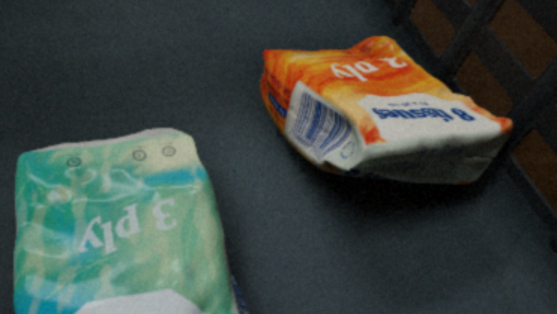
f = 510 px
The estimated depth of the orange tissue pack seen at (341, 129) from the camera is 6 inches.
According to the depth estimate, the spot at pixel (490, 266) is 7 inches from the camera.
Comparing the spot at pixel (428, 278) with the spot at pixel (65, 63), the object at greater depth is the spot at pixel (65, 63).
